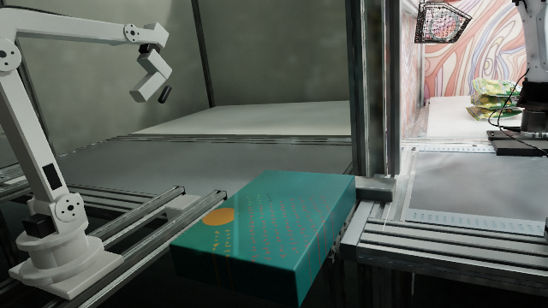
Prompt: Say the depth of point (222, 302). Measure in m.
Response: Roughly 1.5 m

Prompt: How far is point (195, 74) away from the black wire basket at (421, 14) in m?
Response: Roughly 1.3 m

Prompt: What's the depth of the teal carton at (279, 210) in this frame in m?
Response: Roughly 0.5 m

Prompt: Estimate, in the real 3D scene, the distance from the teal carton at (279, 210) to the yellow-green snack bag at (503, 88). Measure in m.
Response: Roughly 0.9 m

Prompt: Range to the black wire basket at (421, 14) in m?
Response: Roughly 1.2 m

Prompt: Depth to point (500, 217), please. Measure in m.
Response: Roughly 0.5 m

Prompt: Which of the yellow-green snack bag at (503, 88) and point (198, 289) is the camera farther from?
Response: Point (198, 289)

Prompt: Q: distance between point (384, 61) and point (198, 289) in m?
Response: Roughly 1.4 m

